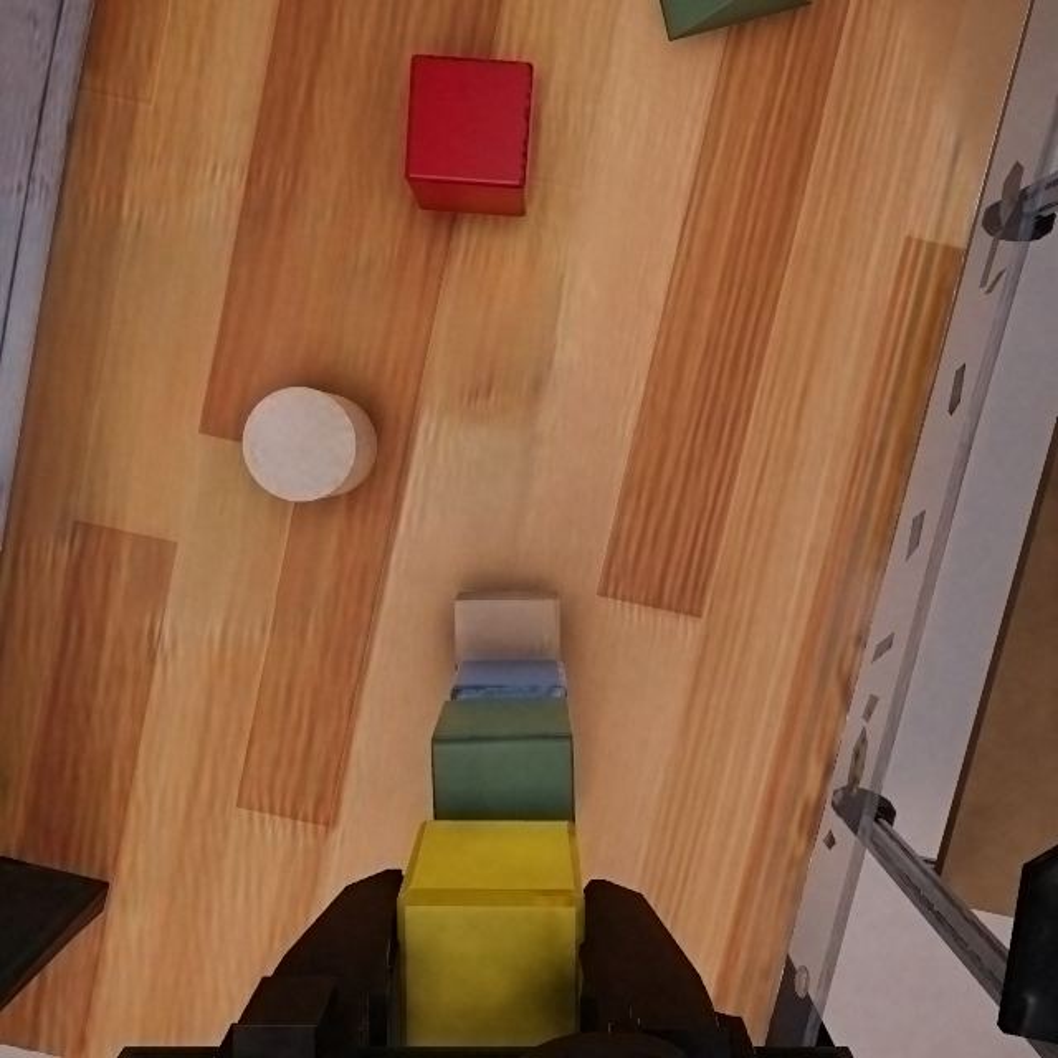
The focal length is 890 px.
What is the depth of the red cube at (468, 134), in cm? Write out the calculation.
Actual size ≈ 3.9 cm
Endpoints: (463, 213), (473, 58)
Apparent size = √((473 − 463)² + (213 − 58)²) = 155 px
Depth = focal length × actual size ÷ apparent size = 890 × 3.9 ÷ 155 = 22.4 cm
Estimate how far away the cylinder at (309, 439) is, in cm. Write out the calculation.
Actual size ≈ 2.8 cm
Endpoints: (309, 388), (309, 500)
Apparent size = 500 − 388 = 112 px
Depth = focal length × actual size ÷ apparent size = 890 × 2.8 ÷ 112 = 22.2 cm
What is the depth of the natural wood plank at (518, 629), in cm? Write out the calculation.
Actual size ≈ 2.9 cm
Endpoints: (454, 631), (560, 629)
Apparent size = √((560 − 454)² + (631 − 629)²) = 106 px
Depth = focal length × actual size ÷ apparent size = 890 × 2.9 ÷ 106 = 24.3 cm
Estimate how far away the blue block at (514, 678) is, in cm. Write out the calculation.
Actual size ≈ 2.7 cm
Endpoints: (454, 680), (565, 677)
Apparent size = √((565 − 454)² + (680 − 677)²) = 111 px
Depth = focal length × actual size ÷ apparent size = 890 × 2.7 ÷ 111 = 21.6 cm
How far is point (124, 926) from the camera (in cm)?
26.4
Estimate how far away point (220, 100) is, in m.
0.243
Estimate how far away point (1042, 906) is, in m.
0.280
